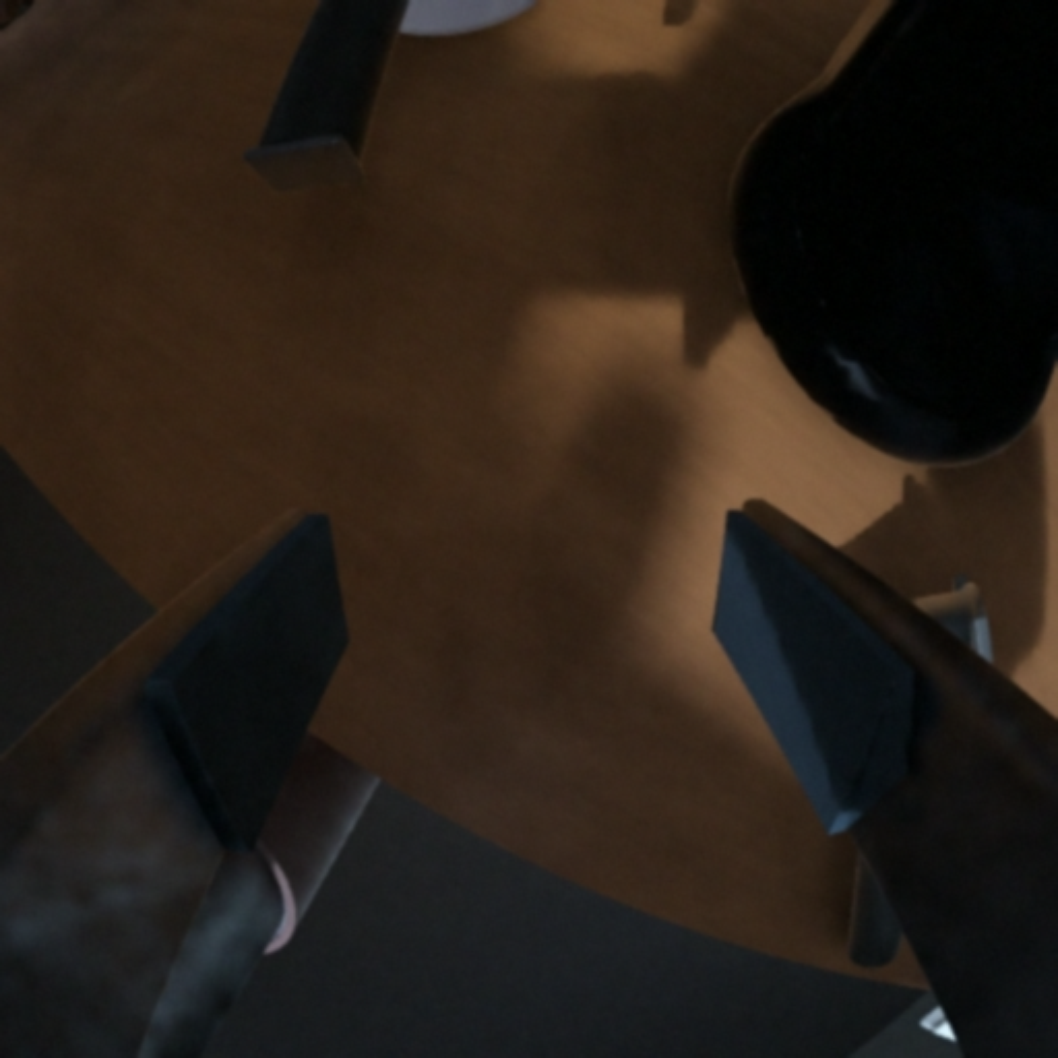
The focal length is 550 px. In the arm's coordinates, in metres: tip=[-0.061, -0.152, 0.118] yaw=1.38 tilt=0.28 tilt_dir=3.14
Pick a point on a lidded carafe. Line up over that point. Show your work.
Lidded carafe: pixel (325, 60)
Where the gripper would land: (540, 527)
Error right in the image ≈ -0.046 m
Error up in the image ≈ 0.118 m
Image right, in the arm's axes = (cos(yaw), sin(yaw)) = (cos(1.38), sin(1.38)) = (0.190, 0.982)
Image up, in the arm's axes = (-sin(yaw), cos(yaw)) = (-0.982, 0.190)
Move = error right × image right + error up × image up = -0.046 × (0.190, 0.982) + 0.118 × (-0.982, 0.190) = (-0.125, -0.023) m
New position = tip + move = (-0.061, -0.152) + (-0.125, -0.023) = (-0.186, -0.175) m
Distance to move = √((-0.125)² + (-0.023)²) = 0.127 m
Already lined up (within 0.02 m)? 0.127 ≥ 0.02, so no
